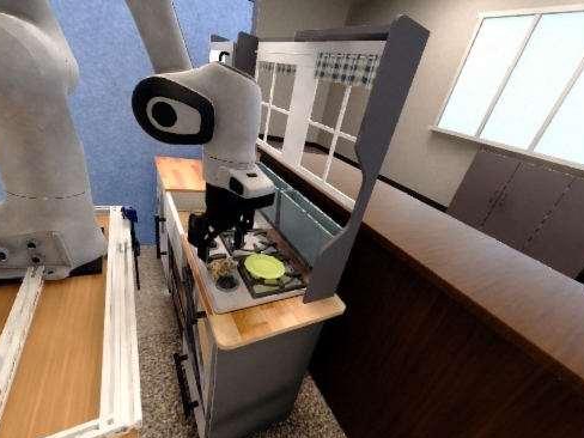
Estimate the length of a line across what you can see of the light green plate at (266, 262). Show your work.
Real size ≈ 9.2 cm
Edges: (245, 261), (284, 271)
Size in the image = √((284 - 245)² + (271 - 261)²) = 40 px
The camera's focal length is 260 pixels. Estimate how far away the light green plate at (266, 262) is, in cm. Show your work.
Depth = focal length × real size / size in the image = 260 × 9.2 / 40 = 59.8 cm
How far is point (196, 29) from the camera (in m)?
1.061
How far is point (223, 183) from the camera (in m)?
0.427
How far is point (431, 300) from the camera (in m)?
0.566
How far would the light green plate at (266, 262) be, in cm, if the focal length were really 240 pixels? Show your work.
Depth = focal length × real size / size in the image = 240 × 9.2 / 40 = 55.2 cm
